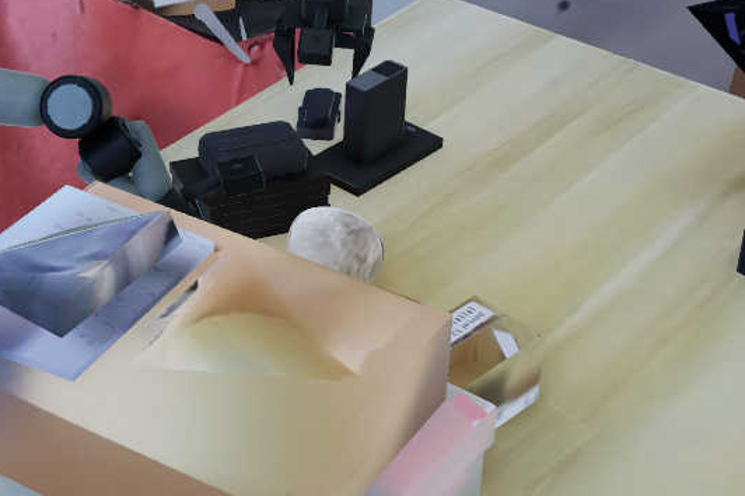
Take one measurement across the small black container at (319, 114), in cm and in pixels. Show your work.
Real span ≈ 5.5 cm
Opposite edges: (298, 110), (340, 117)
Span in pixels = √((340 − 298)² + (117 − 110)²) = 43 px
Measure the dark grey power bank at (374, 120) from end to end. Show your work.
Real span ≈ 11.4 cm
Opposite edges: (373, 158), (377, 64)
Span in pixels = √((377 − 373)² + (158 − 64)²) = 94 px
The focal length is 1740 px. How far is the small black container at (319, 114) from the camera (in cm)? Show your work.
Depth = focal length × real span / span in pixels = 1740 × 5.5 / 43 = 222.6 cm
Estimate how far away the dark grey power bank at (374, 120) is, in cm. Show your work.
Depth = focal length × real span / span in pixels = 1740 × 11.4 / 94 = 211.0 cm
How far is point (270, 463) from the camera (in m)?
1.192
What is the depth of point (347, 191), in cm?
209.3
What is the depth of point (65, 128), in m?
1.724
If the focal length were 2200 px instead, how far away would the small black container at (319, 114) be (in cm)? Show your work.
Depth = focal length × real span / span in pixels = 2200 × 5.5 / 43 = 281.4 cm
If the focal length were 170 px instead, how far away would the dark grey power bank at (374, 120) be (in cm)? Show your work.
Depth = focal length × real span / span in pixels = 170 × 11.4 / 94 = 20.6 cm
